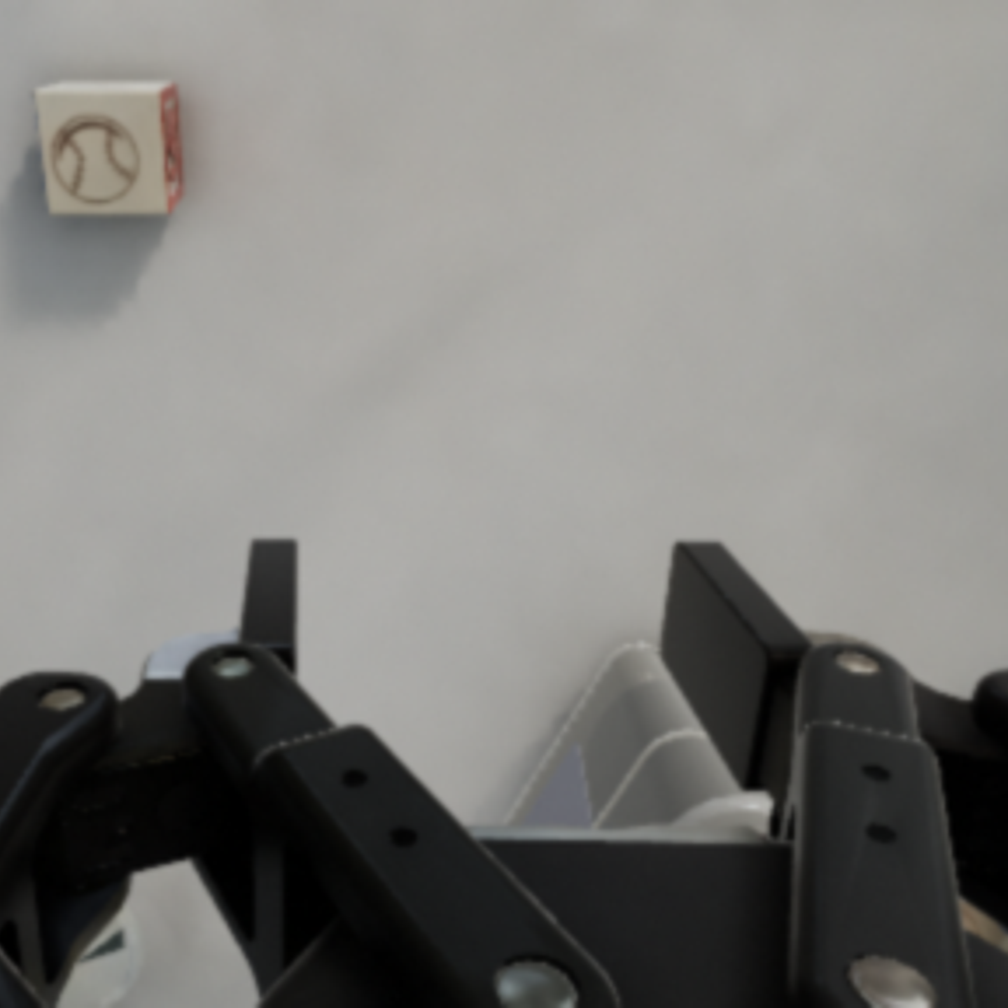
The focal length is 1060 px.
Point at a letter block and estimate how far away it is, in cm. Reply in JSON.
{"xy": [124, 159], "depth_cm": 26.2}
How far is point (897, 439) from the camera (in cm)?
33.4
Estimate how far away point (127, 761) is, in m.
0.114
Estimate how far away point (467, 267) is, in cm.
30.6
